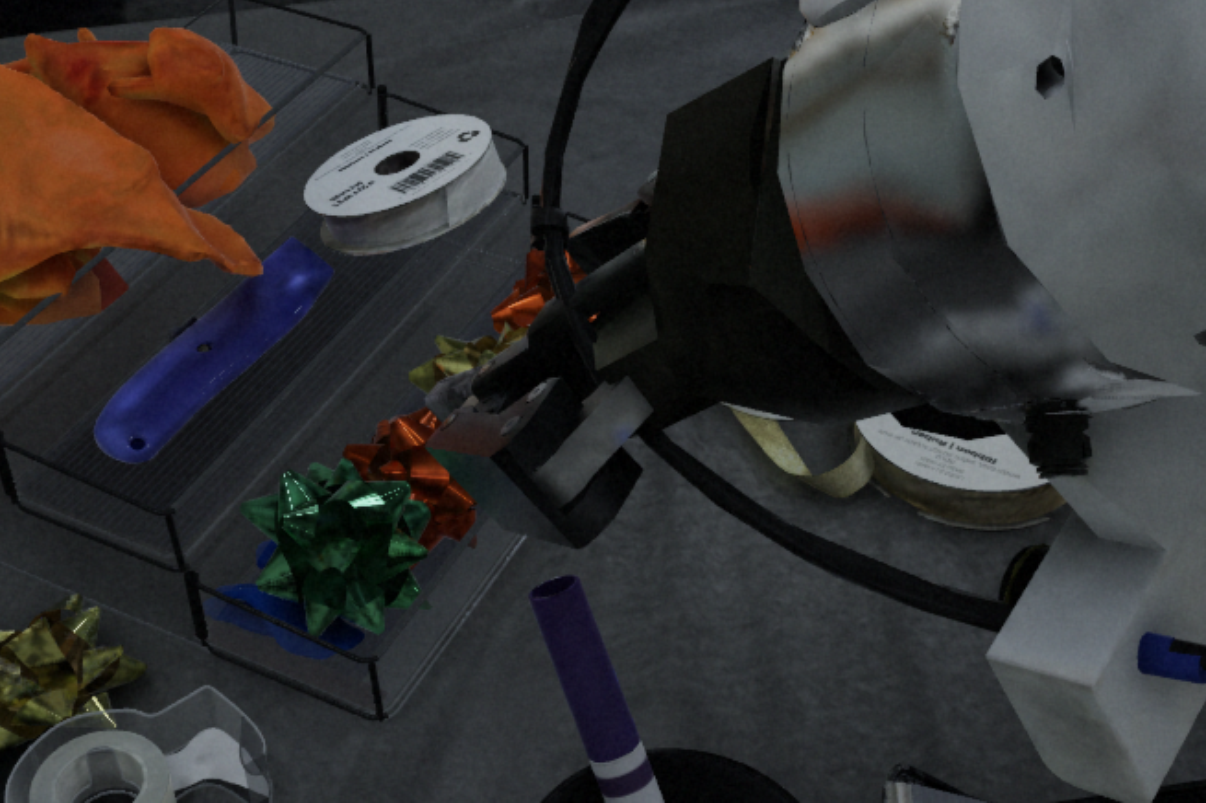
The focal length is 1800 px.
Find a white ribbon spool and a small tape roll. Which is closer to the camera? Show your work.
White ribbon spool: pixel (435, 175), depth ≈ 71.8 cm
Small tape roll: pixel (87, 743), depth ≈ 57.9 cm
Depths: 57.9 < 71.8
Answer: small tape roll
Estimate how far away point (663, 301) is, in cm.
34.3
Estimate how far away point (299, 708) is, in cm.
61.9
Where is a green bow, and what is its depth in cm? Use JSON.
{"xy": [356, 538], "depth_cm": 63.3}
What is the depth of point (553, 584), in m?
0.463
